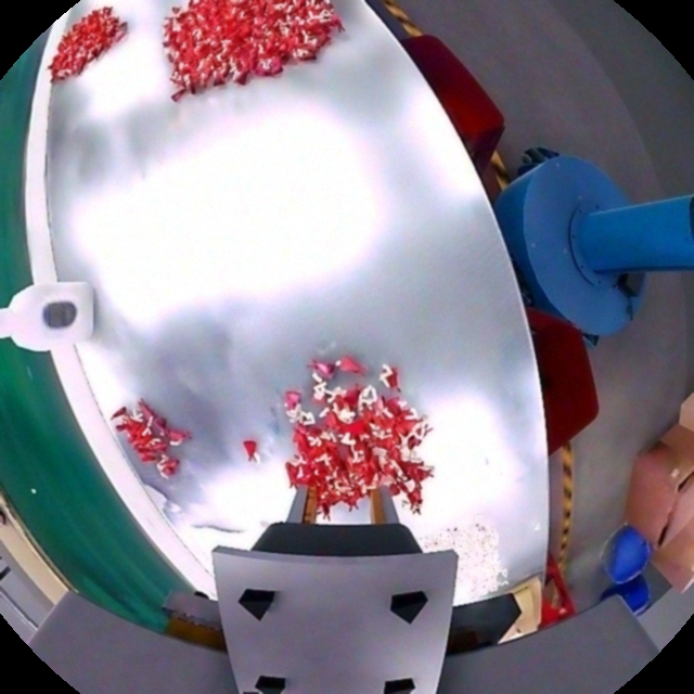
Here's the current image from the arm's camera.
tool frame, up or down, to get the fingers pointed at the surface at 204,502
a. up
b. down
b
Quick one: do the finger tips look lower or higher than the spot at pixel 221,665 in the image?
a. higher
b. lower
a
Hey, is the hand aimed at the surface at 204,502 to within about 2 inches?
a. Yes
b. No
b
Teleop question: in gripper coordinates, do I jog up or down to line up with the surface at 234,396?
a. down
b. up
b
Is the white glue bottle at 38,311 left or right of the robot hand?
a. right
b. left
b
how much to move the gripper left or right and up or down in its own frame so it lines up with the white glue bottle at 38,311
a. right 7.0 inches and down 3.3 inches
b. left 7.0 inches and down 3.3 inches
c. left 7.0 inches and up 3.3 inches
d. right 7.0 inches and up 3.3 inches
c
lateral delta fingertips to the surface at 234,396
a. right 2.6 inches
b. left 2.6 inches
b
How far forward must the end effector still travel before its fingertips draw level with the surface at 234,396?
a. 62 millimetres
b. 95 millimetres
a
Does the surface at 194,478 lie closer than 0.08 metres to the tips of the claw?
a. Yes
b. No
b
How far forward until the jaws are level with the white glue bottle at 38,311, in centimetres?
1.1 centimetres
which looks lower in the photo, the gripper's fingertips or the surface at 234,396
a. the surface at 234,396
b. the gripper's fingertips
b
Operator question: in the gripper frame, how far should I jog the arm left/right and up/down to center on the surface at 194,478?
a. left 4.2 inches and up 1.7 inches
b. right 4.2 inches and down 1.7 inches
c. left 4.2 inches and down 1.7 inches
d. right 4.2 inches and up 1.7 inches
c
